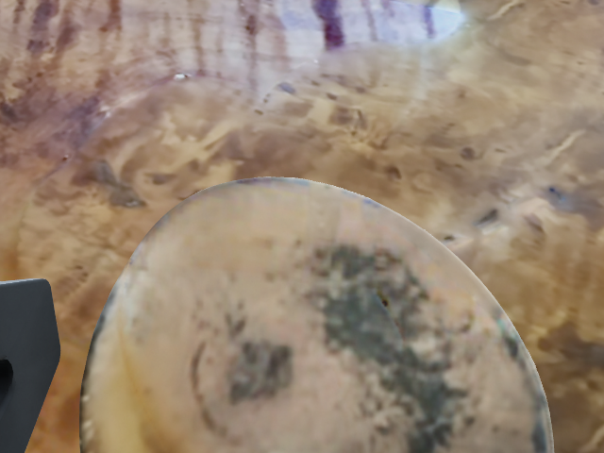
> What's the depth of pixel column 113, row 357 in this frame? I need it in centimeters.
9.5 centimeters
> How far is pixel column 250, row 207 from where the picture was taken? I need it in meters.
0.105 meters
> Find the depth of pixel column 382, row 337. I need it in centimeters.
9.6 centimeters
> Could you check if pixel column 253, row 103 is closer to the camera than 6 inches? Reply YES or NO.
NO
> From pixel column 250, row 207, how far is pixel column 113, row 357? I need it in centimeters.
3.5 centimeters
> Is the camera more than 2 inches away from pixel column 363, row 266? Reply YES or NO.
YES
